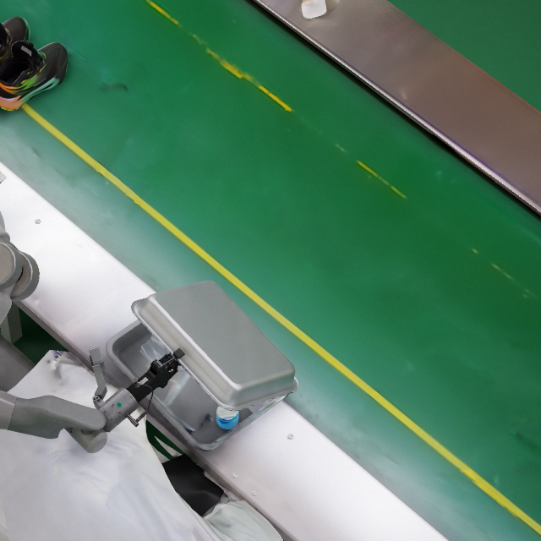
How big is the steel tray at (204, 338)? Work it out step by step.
True size ≈ 33.9 cm
Edges: (167, 290), (270, 400)
Size in pixels = sqrt((270 - 167)^2 + (400 - 290)^2) = 151 px
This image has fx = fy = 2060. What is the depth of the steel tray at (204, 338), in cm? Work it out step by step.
Distance from the camera = focal length * true size / size in pixels = 2060 * 33.9 / 151 = 462.5 cm
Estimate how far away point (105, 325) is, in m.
4.735
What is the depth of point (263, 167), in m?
5.031
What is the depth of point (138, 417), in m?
4.417
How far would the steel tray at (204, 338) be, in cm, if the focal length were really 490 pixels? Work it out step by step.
Distance from the camera = focal length * true size / size in pixels = 490 * 33.9 / 151 = 110.0 cm
